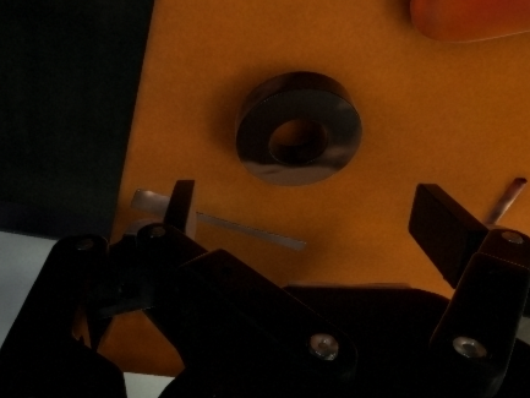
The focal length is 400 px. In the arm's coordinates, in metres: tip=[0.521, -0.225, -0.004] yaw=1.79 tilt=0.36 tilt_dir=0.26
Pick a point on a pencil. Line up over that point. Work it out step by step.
Pencil: pixel (503, 206)
Spot straight below the gripper: (282, 100)
Gap right in the picture ≈ 0.177 m
Gap up in the picture ≈ -0.101 m
Picture right, in the arm's axes = (cos(yaw), sin(yaw)) = (cos(1.79), sin(1.79)) = (-0.217, 0.976)
Picture up, in the arm's axes = (-sin(yaw), cos(yaw)) = (-0.976, -0.217)
Move = gap right · picture right + gap up · picture up = 0.177 · (-0.217, 0.976) + (-0.101) · (-0.976, -0.217) = (0.060, 0.195) m
Goal = tip + move = (0.521, -0.225) + (0.060, 0.195) = (0.581, -0.030) m
Distance to move = √(0.060² + 0.195²) = 0.204 m
Lined up already (within 0.02 m)? 0.204 ≥ 0.02, so no
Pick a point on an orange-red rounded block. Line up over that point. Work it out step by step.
Orange-red rounded block: pixel (475, 3)
Spot straight below the gripper: (282, 100)
Gap right in the picture ≈ 0.081 m
Gap up in the picture ≈ 0.054 m
Picture right, in the arm's axes = (cos(yaw), sin(yaw)) = (cos(1.79), sin(1.79)) = (-0.217, 0.976)
Picture up, in the arm's axes = (-sin(yaw), cos(yaw)) = (-0.976, -0.217)
Move = gap right · picture right + gap up · picture up = 0.081 · (-0.217, 0.976) + 0.054 · (-0.976, -0.217) = (-0.070, 0.067) m
Goal = tip + move = (0.521, -0.225) + (-0.070, 0.067) = (0.451, -0.158) m
Distance to move = √((-0.070)² + 0.067²) = 0.097 m
Lined up already (within 0.02 m)? 0.097 ≥ 0.02, so no
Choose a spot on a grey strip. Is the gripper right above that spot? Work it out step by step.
Grey strip: pixel (266, 234)
Spot straight below the gripper: (282, 100)
Gap right in the picture ≈ 0.004 m
Gap up in the picture ≈ -0.140 m
Picture right, in the arm's axes = (cos(yaw), sin(yaw)) = (cos(1.79), sin(1.79)) = (-0.217, 0.976)
Picture up, in the arm's axes = (-sin(yaw), cos(yaw)) = (-0.976, -0.217)
Move = gap right · picture right + gap up · picture up = 0.004 · (-0.217, 0.976) + (-0.140) · (-0.976, -0.217) = (0.136, 0.034) m
Goal = tip + move = (0.521, -0.225) + (0.136, 0.034) = (0.657, -0.191) m
Distance to move = √(0.136² + 0.034²) = 0.140 m
Lined up (within 0.02 m)? 0.140 ≥ 0.02, so no
